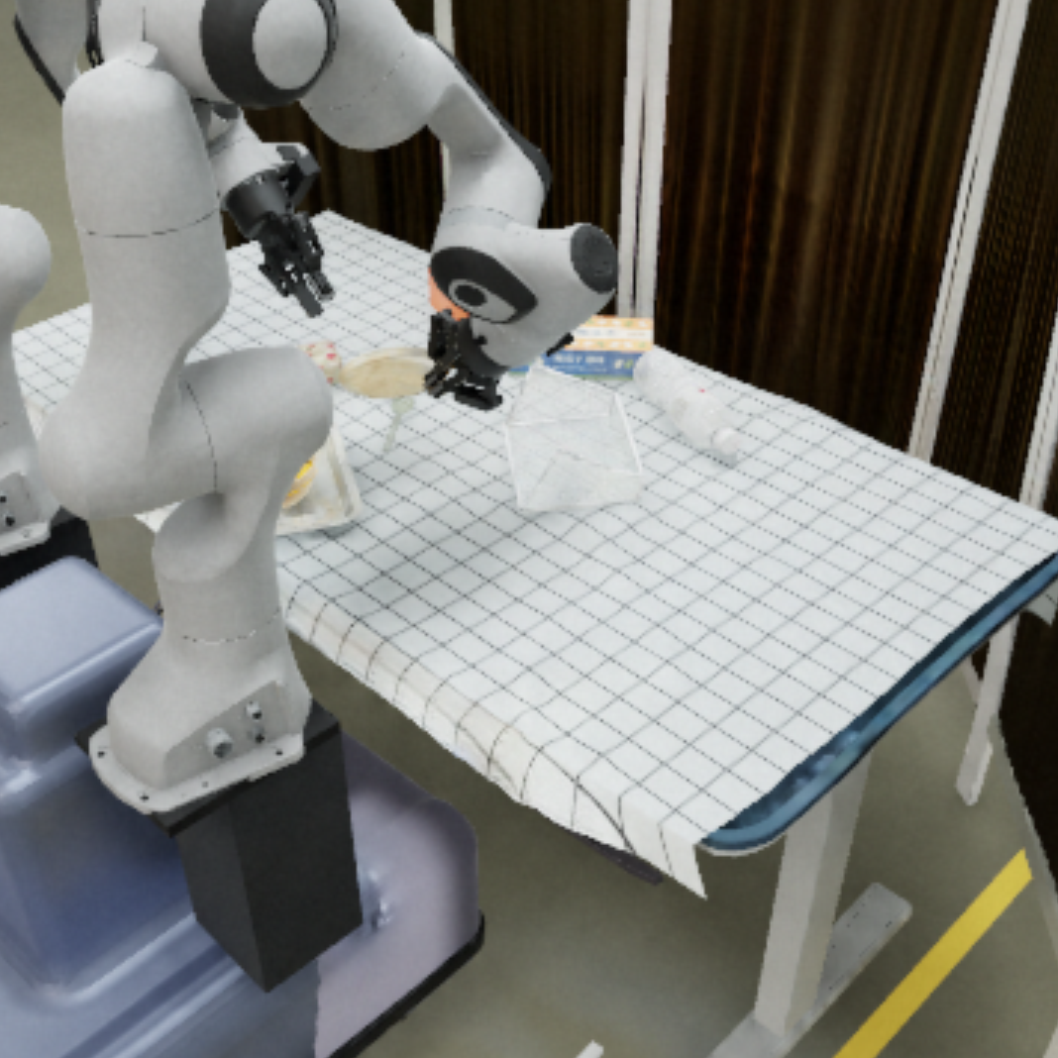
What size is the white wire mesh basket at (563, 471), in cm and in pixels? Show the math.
Physical size ≈ 16.0 cm
Edge pixels: (505, 441), (629, 429)
Apparent size = √((629 - 505)² + (441 - 429)²) = 125 px
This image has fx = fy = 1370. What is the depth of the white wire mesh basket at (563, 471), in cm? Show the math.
Depth = focal length · physical size / apparent size = 1370 · 16.0 / 125 = 175.4 cm
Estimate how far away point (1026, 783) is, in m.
1.948
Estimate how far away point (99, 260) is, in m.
1.036
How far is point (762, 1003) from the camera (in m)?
1.860
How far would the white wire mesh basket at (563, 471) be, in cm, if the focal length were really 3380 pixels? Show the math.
Depth = focal length · physical size / apparent size = 3380 · 16.0 / 125 = 432.6 cm
